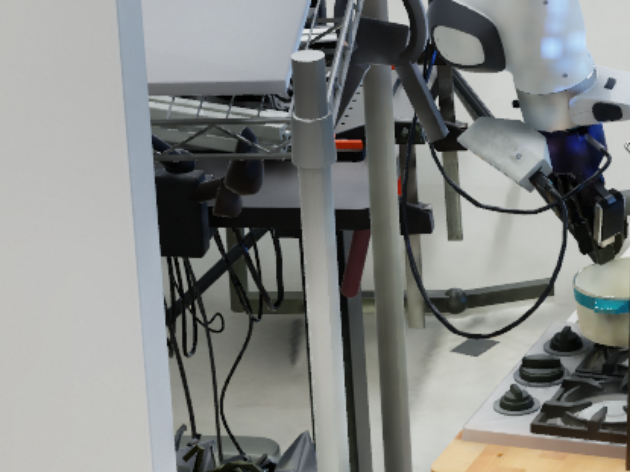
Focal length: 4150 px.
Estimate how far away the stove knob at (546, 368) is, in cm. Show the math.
Real span ≈ 4.8 cm
Edges: (519, 368), (564, 368)
Span in the image = 564 − 519 = 45 px
Distance = focal length × real span / span in the image = 4150 × 4.8 / 45 = 442.7 cm
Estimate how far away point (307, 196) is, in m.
3.077
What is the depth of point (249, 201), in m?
4.583
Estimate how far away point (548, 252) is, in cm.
630.7
